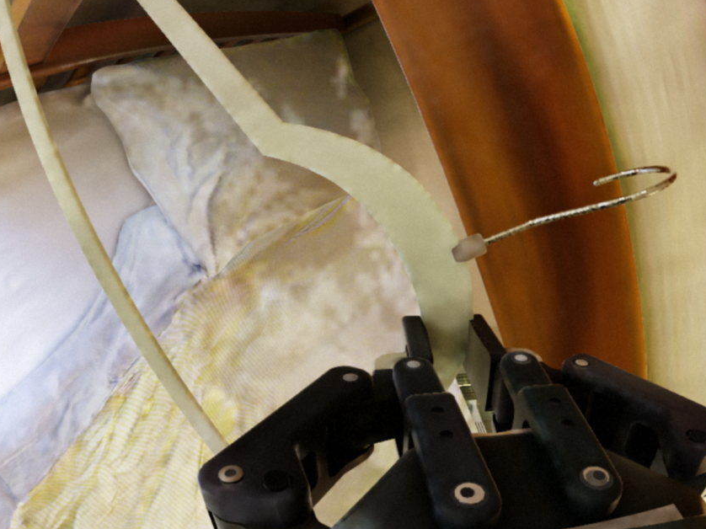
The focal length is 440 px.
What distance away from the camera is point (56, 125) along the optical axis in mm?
574

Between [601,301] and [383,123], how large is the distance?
4.105 ft

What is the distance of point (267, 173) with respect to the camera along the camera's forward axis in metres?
0.78

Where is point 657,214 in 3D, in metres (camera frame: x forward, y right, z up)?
(0.208, 0.175, 0.031)

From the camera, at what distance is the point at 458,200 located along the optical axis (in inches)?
9.61

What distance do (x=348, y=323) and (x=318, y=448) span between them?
104.4 cm

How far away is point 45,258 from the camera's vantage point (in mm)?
563

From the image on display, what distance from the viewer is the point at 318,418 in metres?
0.10

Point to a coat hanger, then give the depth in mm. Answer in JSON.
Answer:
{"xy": [377, 175], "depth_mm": 143}

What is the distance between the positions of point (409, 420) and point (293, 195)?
0.78 m

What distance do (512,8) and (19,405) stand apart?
673mm

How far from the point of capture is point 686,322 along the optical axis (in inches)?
8.81

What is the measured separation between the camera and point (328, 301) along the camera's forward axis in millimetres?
1115

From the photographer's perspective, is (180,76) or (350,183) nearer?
(350,183)

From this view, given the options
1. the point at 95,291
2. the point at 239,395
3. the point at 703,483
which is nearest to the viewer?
the point at 703,483

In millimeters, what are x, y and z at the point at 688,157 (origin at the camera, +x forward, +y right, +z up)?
(185, 183, 61)

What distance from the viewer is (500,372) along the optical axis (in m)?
0.12

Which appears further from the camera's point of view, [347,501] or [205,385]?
[347,501]
